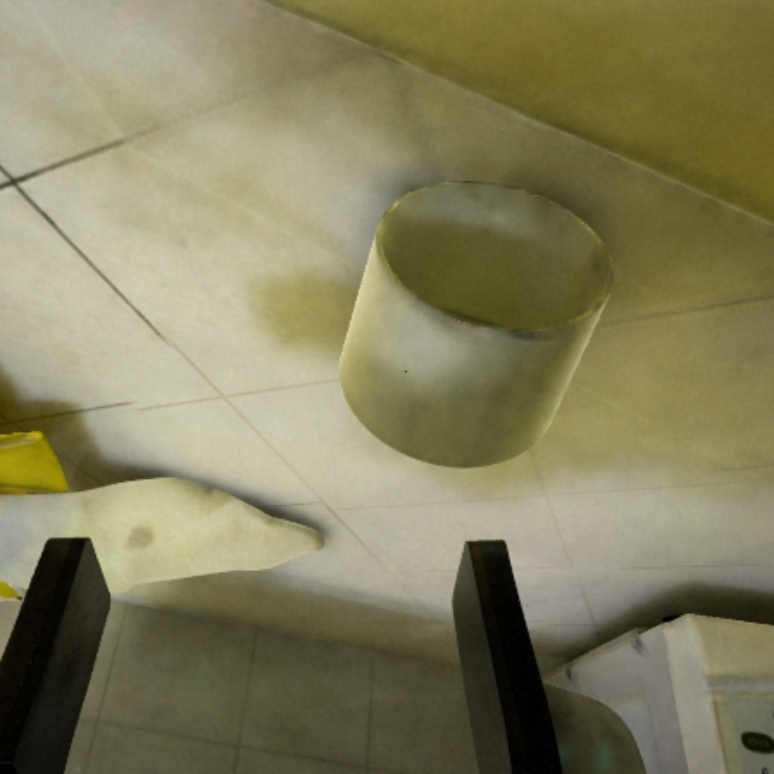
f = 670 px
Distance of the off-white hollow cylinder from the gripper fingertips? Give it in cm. 10.7
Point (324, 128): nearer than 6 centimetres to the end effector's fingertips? No
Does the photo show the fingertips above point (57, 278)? No
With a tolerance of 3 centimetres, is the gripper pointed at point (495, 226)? No
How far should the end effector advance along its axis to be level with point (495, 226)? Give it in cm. 8.3
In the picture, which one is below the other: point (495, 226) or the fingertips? The fingertips
